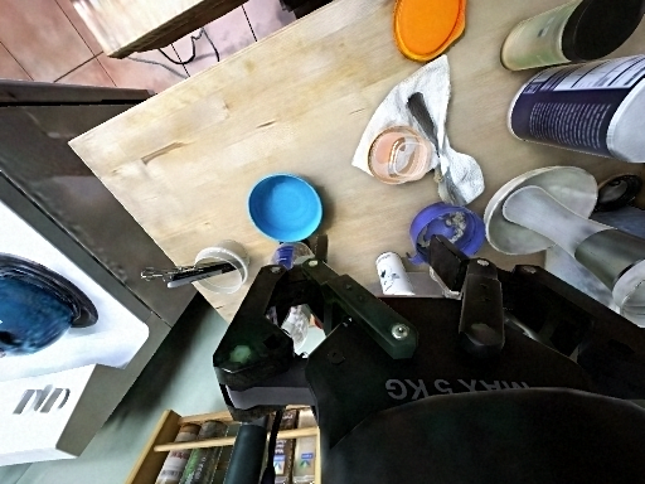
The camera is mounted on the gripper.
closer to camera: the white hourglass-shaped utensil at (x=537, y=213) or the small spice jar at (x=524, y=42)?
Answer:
the small spice jar
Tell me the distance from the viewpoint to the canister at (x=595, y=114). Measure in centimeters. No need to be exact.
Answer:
around 21 cm
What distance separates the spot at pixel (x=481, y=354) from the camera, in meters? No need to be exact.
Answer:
around 0.07 m
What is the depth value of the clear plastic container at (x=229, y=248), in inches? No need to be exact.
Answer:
around 16 in
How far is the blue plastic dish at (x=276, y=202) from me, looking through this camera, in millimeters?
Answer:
around 387 mm
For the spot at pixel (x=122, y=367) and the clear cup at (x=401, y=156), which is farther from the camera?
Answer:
the spot at pixel (x=122, y=367)
